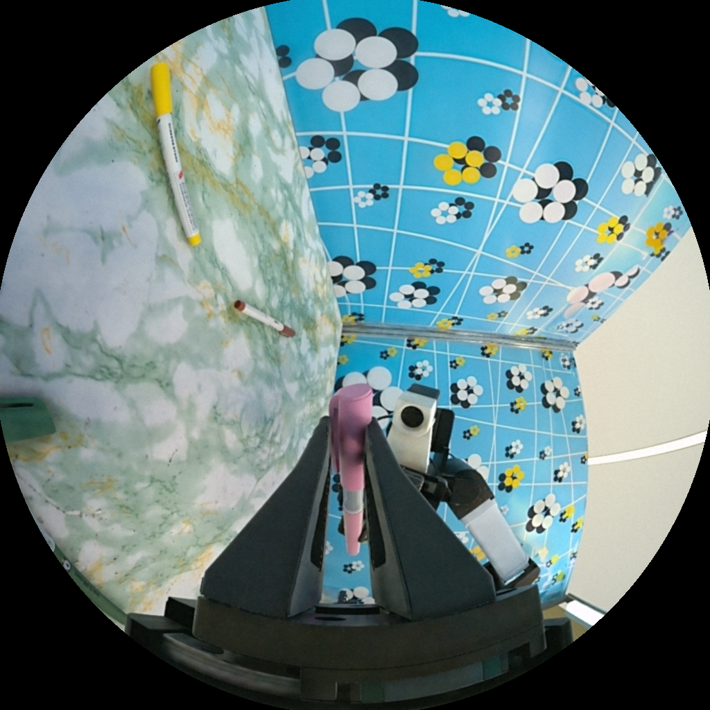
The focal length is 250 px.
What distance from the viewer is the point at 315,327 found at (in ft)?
1.62

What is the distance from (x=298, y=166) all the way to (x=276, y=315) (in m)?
0.24

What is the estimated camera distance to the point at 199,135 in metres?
0.11

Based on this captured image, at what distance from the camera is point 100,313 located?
7.8 cm

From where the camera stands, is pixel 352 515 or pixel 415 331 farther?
pixel 415 331

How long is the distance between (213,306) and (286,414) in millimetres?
222

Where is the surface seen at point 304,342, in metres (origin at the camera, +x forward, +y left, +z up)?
(0.431, 0.088, 0.021)

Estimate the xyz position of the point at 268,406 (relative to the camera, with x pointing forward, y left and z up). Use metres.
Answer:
(0.299, 0.110, -0.066)

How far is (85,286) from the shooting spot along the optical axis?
0.07 m

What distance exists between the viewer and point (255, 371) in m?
0.26

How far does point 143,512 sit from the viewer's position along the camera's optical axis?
9.6 centimetres

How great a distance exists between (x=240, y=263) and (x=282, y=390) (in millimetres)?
193

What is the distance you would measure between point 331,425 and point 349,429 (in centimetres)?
1.1

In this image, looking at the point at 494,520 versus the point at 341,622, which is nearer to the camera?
the point at 341,622

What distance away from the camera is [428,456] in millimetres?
219

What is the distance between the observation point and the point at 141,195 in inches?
3.37

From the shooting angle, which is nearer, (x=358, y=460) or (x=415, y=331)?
(x=358, y=460)

